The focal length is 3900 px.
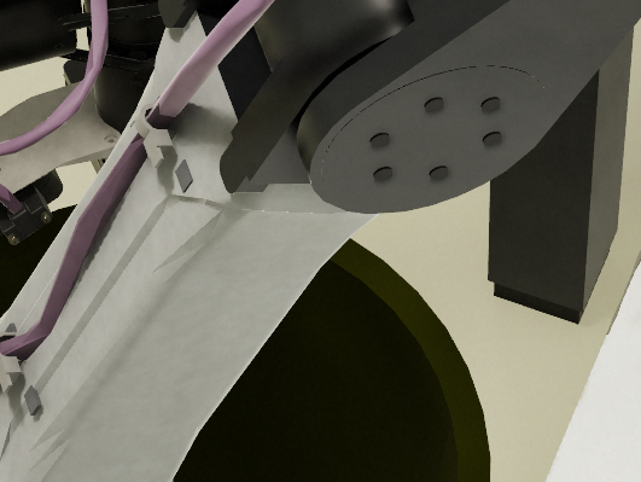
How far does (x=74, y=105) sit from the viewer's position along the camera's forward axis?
166.0cm

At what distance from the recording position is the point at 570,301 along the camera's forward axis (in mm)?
2135

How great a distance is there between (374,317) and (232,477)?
224 millimetres

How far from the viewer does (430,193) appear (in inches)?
37.46

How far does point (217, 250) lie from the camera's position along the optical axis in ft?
3.23

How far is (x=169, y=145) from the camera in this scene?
97.7cm

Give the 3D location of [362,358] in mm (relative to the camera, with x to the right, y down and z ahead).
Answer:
(20, 56, 1882)

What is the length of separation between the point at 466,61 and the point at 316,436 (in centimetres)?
107.8

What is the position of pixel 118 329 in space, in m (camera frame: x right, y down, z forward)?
(-0.052, 0.023, 1.016)

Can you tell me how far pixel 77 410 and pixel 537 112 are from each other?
0.573 ft

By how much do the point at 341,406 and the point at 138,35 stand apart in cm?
26.5

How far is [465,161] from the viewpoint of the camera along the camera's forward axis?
94.3 centimetres

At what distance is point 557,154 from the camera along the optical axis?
200.6cm

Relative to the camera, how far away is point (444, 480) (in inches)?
72.02

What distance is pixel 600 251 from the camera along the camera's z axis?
2.13 m

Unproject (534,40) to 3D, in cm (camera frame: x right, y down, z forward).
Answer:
(5.0, -4.6, 90.7)
